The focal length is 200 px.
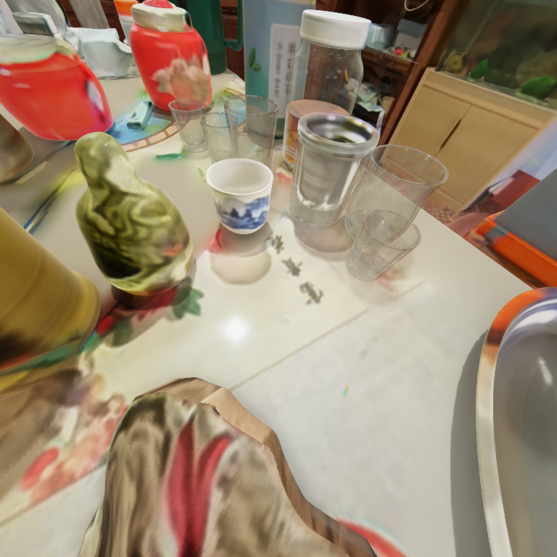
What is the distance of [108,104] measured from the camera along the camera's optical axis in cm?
31.9

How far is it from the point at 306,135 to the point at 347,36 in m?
0.133

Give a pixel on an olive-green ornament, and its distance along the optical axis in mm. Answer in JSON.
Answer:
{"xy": [116, 209], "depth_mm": 125}

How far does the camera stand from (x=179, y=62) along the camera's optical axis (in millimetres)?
336

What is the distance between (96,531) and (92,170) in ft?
0.616

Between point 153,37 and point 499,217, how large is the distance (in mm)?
573

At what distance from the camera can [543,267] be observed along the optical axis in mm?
233

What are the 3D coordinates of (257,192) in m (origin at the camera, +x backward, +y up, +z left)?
(-0.175, 0.076, 0.018)

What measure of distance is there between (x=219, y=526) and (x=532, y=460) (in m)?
0.200

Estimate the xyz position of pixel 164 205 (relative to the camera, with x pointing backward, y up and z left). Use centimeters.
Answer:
(-13.7, 5.0, 7.9)

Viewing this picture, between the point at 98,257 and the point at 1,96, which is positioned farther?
the point at 1,96

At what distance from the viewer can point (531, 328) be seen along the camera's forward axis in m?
0.184

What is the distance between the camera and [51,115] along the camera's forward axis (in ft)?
0.880

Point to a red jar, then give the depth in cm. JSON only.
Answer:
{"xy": [182, 62], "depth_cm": 33.7}

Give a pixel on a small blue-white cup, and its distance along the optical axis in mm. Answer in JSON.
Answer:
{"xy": [252, 178], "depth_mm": 216}

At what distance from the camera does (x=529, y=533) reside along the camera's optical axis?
0.371 ft

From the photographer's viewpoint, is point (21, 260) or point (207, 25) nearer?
point (21, 260)

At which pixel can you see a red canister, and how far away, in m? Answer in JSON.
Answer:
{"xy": [45, 115], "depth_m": 0.266}

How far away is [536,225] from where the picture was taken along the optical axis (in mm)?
231

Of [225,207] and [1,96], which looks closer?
[225,207]

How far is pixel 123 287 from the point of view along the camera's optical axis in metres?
0.154
